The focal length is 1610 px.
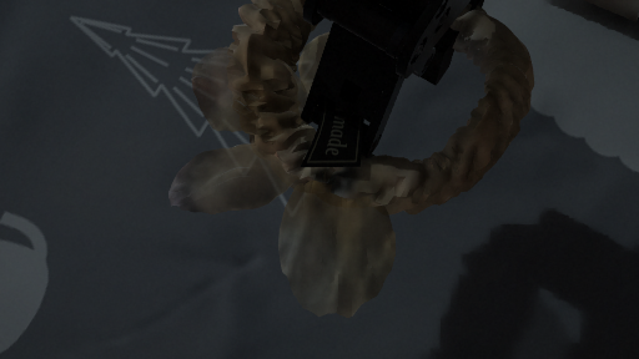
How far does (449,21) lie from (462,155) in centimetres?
3.6

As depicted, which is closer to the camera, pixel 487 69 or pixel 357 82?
pixel 357 82

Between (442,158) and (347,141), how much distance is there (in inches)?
0.87

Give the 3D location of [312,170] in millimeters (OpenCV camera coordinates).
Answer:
(-2, -2, 357)

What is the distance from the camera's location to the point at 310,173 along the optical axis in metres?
0.36

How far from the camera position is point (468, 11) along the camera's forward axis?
384 mm

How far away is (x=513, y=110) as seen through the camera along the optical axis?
14.47 inches

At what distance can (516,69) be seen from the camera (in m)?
0.37

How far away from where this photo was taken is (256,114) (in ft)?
1.18

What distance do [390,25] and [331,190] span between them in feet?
0.17

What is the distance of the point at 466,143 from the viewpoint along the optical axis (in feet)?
1.19

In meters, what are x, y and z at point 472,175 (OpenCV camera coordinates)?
(0.034, -0.001, 0.362)

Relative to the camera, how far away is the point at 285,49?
0.37 m

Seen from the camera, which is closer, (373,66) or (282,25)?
(373,66)

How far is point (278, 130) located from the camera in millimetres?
359

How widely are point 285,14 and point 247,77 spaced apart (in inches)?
0.73

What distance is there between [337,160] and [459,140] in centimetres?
2.9

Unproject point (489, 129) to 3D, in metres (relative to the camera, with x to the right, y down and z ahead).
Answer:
(0.038, -0.011, 0.362)

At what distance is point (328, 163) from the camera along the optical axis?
0.36m
